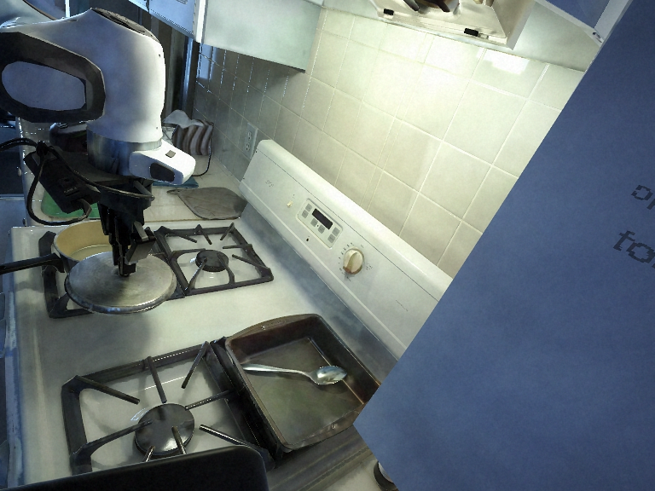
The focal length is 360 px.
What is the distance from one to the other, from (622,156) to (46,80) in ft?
1.654

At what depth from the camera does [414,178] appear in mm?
745

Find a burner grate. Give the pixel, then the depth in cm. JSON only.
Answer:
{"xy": [84, 456], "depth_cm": 46.0}

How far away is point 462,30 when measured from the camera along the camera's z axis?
1.969 ft

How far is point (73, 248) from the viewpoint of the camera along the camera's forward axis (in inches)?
29.03

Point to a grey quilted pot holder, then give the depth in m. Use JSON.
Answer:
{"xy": [234, 205], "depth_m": 1.158}

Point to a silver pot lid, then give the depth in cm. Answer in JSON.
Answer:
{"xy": [111, 293], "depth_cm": 54.9}

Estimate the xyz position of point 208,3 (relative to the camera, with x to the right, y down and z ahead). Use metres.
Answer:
(-0.254, -0.516, 0.764)

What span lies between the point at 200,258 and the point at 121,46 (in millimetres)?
584

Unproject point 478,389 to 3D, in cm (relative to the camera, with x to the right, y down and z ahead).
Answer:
(12.1, 11.5, 28.7)

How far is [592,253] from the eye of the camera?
0.228 m

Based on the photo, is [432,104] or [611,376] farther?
[432,104]

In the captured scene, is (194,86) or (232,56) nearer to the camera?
(232,56)

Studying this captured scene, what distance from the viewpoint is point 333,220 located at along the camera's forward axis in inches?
31.33

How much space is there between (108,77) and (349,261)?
483 mm

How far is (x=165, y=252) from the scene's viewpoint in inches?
34.25

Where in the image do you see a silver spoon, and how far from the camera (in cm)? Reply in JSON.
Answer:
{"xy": [321, 378], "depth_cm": 65.2}

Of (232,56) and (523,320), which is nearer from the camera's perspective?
(523,320)

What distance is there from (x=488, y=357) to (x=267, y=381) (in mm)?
435

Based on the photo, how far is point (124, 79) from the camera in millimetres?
405

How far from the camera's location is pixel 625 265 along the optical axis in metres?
0.215
